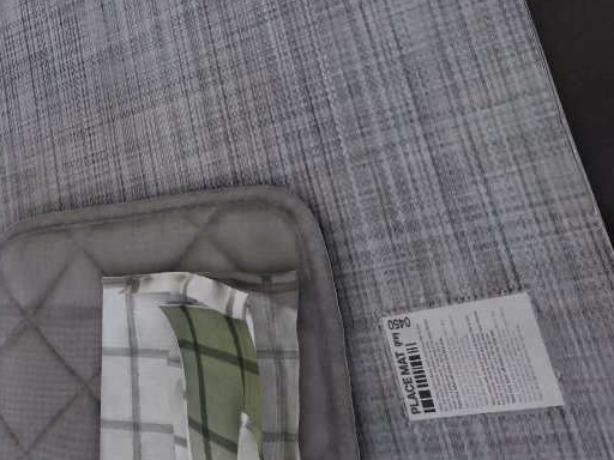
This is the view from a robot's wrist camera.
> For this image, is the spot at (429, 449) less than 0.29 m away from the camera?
Yes
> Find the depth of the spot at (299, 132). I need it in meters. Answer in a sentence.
It's about 0.243 m away.
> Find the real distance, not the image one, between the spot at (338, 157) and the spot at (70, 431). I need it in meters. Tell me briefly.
Roughly 0.204 m.
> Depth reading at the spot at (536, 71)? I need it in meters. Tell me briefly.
Estimated at 0.222 m.
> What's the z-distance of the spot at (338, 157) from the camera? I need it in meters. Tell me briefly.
0.239 m.
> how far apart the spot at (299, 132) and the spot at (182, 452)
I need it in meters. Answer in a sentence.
That's roughly 0.164 m.
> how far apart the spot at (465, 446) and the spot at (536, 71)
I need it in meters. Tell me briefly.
Roughly 0.164 m.
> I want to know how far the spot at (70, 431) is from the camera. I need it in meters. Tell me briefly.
Approximately 0.258 m.
